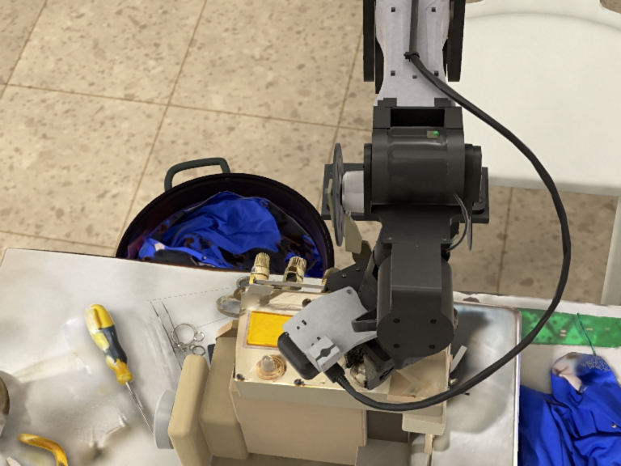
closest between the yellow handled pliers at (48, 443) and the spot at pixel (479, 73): the yellow handled pliers at (48, 443)
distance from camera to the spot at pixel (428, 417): 102.5cm
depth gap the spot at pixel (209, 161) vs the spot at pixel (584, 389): 68.0cm
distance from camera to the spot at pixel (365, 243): 108.1cm
